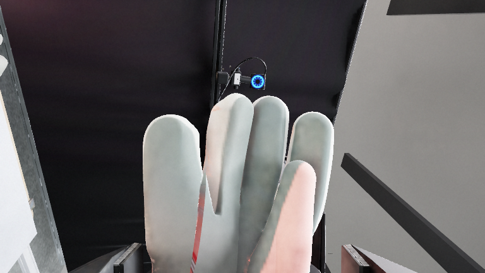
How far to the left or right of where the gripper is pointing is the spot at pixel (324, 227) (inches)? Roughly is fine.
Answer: Roughly 3in right.
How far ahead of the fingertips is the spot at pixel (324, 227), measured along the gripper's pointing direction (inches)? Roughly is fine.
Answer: The spot at pixel (324, 227) is 2in ahead.
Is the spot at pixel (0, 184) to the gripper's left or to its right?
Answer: Left, that's it.
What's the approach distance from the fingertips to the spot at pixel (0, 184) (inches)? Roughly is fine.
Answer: Something like 9in.
